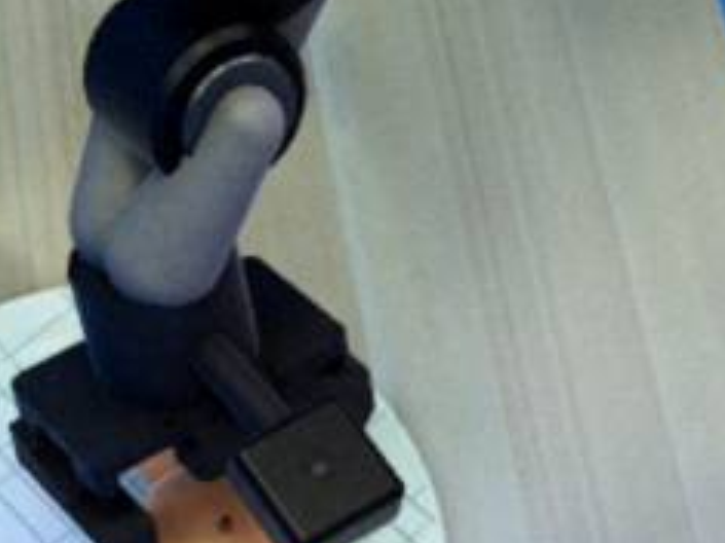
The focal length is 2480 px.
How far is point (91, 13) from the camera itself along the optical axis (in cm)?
113.3

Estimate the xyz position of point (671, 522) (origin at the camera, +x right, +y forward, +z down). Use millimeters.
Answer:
(128, 1029, 104)

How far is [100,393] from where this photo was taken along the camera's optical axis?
83.6 centimetres

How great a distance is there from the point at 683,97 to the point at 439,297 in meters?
0.16

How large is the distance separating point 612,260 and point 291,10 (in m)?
0.35

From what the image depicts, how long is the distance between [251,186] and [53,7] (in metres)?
0.38

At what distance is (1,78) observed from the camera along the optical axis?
111.0 centimetres

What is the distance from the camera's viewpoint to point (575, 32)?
1155 mm

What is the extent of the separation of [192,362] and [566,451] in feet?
0.90

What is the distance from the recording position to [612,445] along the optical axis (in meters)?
1.04

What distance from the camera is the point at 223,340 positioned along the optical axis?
0.81m

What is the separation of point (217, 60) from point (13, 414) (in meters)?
0.30

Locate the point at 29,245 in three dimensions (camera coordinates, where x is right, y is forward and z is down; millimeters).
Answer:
(-144, 1067, -11)

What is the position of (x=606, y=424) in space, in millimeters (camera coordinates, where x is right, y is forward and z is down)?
(103, 1050, 64)

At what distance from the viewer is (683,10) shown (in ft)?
3.83

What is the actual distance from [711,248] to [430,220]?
4.92 inches

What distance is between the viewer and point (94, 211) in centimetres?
80.6

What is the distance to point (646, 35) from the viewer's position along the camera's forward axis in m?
1.16
